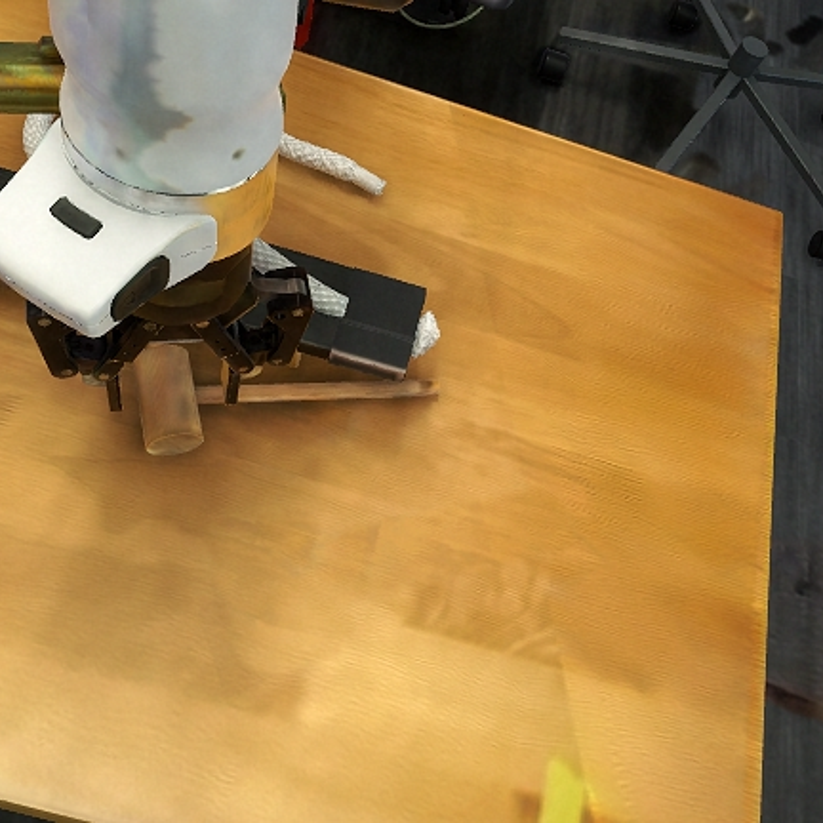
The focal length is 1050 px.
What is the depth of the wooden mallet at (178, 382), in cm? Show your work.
Real span: about 6.7 cm
Edges: (173, 345), (188, 451)
Span in the image = sqrt((188 - 173)^2 + (451 - 345)^2) = 107 px
Depth = focal length * real span / span in the image = 1050 * 6.7 / 107 = 65.7 cm
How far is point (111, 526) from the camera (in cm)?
62.1
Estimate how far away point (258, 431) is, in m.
0.675
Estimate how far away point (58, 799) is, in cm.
54.2
